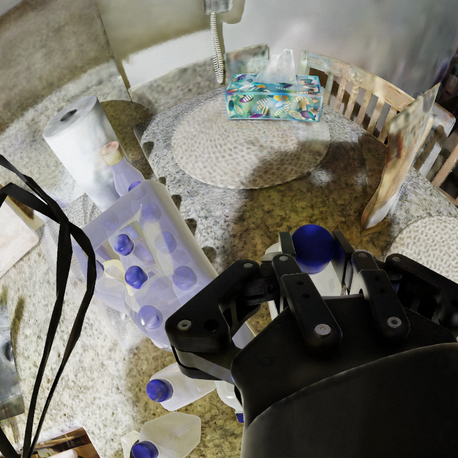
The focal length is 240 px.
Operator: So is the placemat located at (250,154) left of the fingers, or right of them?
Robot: Confirmed: left.
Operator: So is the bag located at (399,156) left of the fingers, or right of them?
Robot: Confirmed: right.
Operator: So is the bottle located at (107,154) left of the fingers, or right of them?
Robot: Confirmed: left.
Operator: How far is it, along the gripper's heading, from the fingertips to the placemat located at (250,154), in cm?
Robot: About 36.0 cm.
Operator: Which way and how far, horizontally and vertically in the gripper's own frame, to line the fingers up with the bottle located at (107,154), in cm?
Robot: The gripper should go 32.9 cm left and 6.6 cm up.
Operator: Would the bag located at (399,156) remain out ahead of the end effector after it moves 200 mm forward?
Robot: No.
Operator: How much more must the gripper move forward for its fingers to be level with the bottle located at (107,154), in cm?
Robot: Approximately 25.1 cm.
